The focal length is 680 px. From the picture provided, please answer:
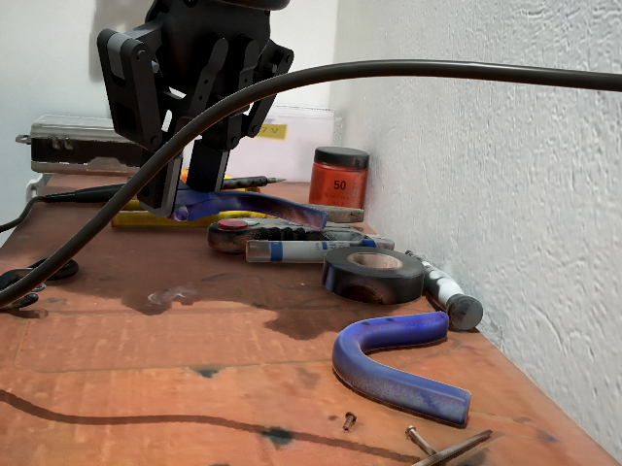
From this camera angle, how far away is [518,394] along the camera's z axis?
0.343 metres

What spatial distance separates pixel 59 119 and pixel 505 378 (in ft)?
1.952

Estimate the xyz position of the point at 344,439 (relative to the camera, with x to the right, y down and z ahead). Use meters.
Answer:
(0.014, 0.088, 0.289)

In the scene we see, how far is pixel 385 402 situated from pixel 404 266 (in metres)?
0.162

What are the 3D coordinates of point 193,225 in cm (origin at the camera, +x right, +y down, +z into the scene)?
(-9.8, -0.6, 56.6)

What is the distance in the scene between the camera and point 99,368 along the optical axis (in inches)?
12.91

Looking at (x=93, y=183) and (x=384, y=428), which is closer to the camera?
(x=384, y=428)

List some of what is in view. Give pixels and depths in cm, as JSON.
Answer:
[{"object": "white black cylinder", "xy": [454, 299], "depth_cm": 41.1}, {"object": "black tape roll", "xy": [402, 278], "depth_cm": 44.5}, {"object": "power cord", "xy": [230, 106], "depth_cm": 22.6}, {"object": "soldering iron", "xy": [110, 190], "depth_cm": 62.6}]

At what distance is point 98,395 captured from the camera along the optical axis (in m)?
0.304

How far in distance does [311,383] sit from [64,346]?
0.128 meters

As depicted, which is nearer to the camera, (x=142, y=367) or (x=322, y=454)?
(x=322, y=454)

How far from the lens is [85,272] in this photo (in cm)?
45.3

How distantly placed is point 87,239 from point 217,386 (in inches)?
4.35

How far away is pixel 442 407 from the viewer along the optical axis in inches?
12.01

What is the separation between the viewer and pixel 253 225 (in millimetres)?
524

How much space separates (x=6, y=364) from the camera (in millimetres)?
323

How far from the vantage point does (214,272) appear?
478 millimetres

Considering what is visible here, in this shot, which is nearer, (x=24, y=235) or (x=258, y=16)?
(x=258, y=16)
